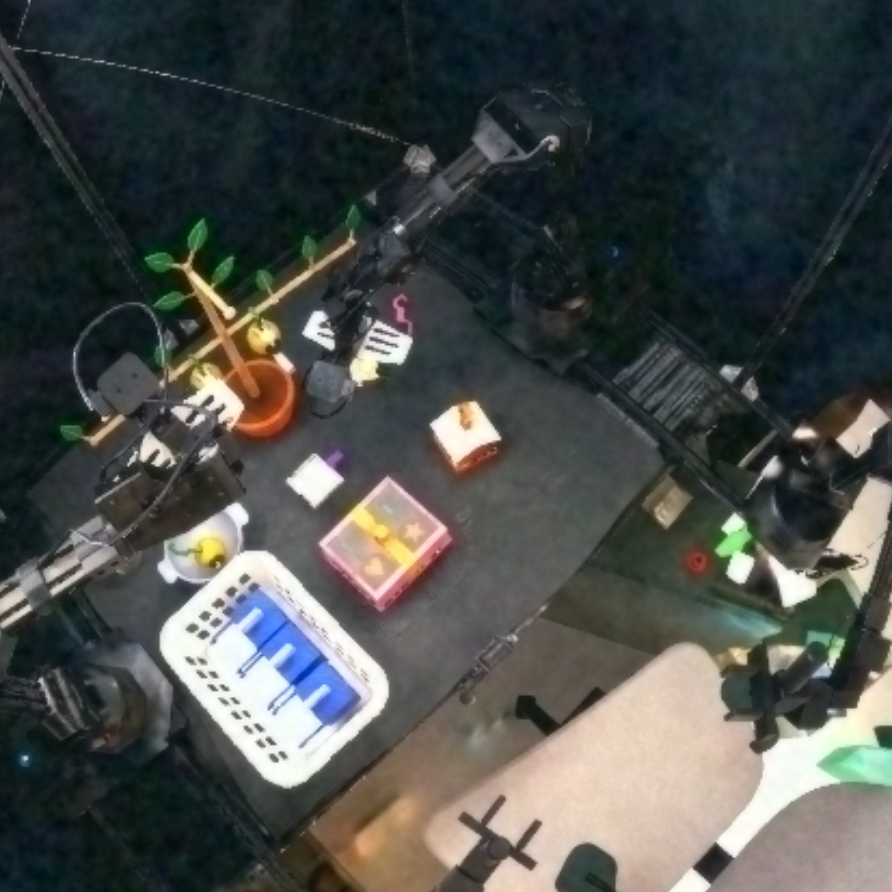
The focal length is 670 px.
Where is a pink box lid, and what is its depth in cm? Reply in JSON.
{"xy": [363, 553], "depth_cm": 91.4}
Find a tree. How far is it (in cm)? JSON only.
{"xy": [266, 392], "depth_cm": 102.8}
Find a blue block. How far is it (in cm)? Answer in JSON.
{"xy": [318, 685], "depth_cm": 84.9}
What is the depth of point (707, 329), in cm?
101.2
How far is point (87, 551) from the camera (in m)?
0.54
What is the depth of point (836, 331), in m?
0.77
